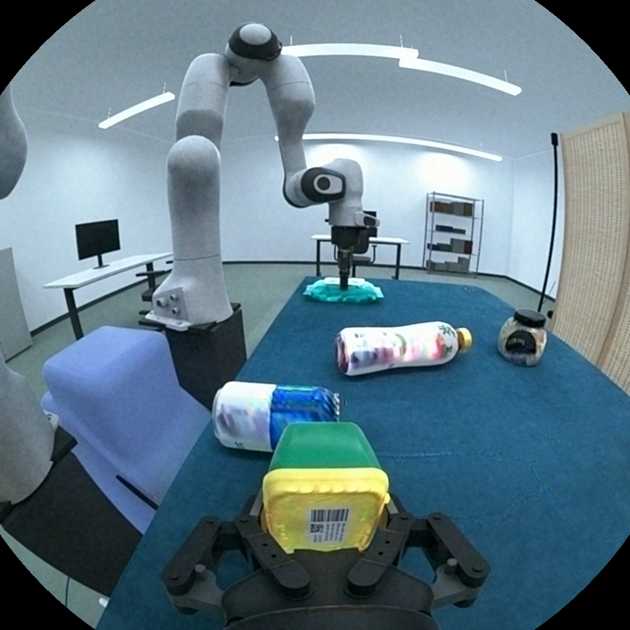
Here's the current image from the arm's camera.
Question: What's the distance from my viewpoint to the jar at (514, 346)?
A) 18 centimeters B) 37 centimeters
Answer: B)

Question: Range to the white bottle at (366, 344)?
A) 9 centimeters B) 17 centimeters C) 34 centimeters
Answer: C)

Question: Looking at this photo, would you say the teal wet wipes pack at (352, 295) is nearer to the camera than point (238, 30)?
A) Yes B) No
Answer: B)

